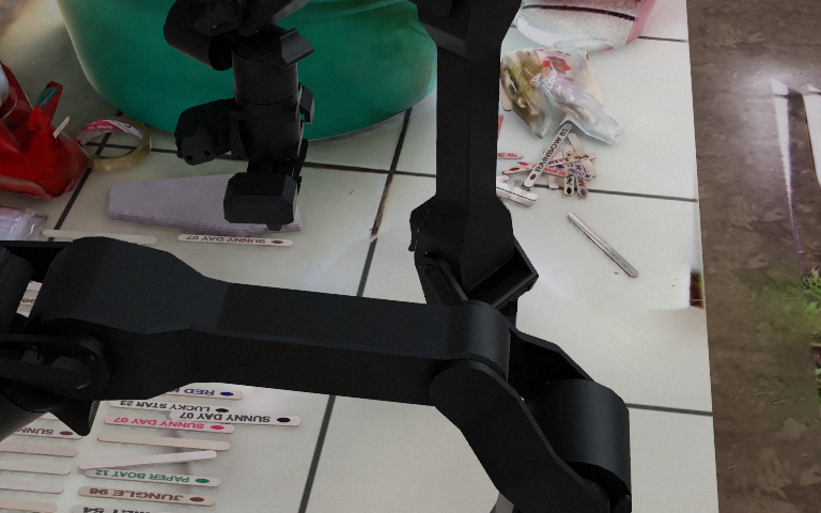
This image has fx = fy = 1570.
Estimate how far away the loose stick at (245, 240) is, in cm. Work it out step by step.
Physical span ≈ 11.3 cm
Opposite edges: (177, 237), (292, 243)
Span in pixels = √((292 - 177)² + (243 - 237)²) = 115 px
Distance from the camera = focal length · physical span / span in pixels = 1570 · 11.3 / 115 = 154.3 cm
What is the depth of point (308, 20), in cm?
154.2
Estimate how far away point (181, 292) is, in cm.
75.7
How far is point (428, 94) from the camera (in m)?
1.720
